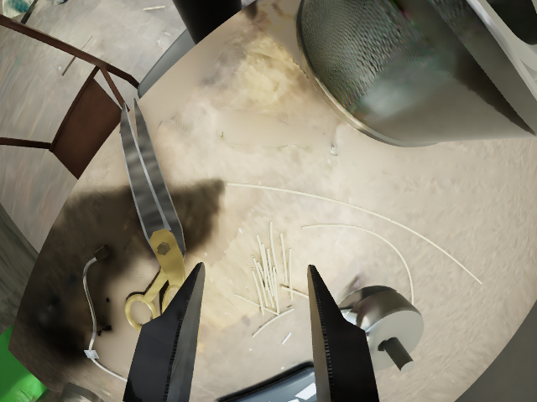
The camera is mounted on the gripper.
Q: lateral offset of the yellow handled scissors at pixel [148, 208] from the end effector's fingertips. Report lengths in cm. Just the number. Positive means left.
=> 9
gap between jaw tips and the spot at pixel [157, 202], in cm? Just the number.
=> 13
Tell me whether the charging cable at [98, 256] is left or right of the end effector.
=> left
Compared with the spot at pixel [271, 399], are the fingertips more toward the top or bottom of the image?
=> top
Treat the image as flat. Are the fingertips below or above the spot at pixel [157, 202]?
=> below
